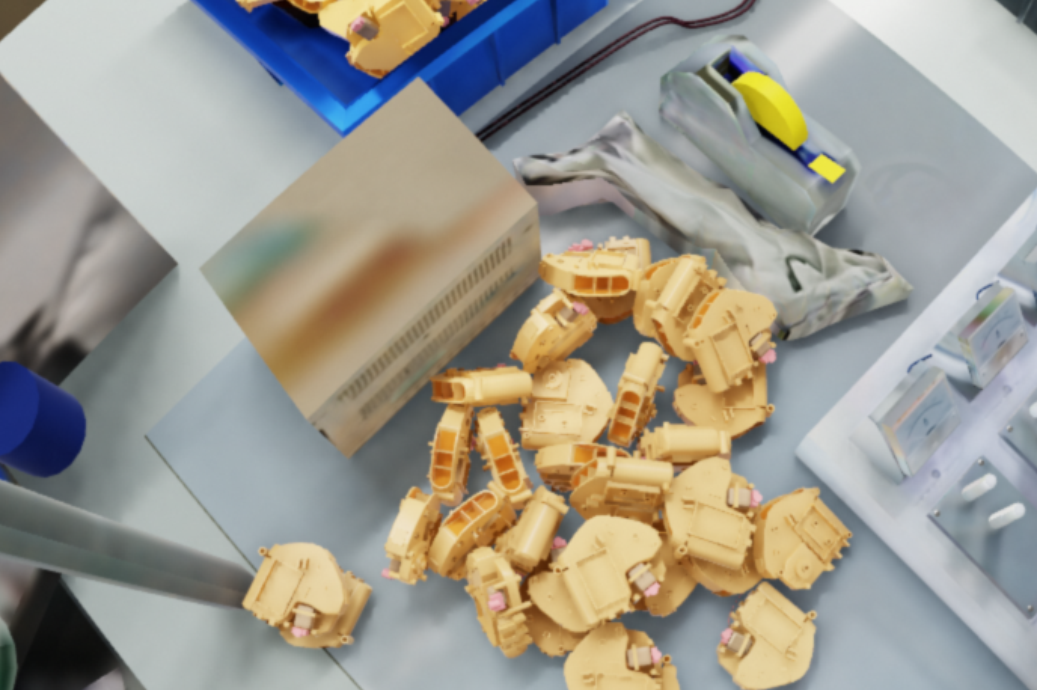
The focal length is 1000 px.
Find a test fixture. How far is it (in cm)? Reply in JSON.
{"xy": [954, 448], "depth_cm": 77.4}
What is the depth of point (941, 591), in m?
0.799
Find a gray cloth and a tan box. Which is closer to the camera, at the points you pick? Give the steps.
Gray cloth: pixel (722, 232), depth ≈ 82.5 cm
Tan box: pixel (409, 255), depth ≈ 73.6 cm
Depths: 73.6 < 82.5
Closer to the camera: tan box
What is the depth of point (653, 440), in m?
0.782
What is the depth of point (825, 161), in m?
0.809
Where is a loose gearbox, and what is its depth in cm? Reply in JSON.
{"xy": [540, 526], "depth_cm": 75.9}
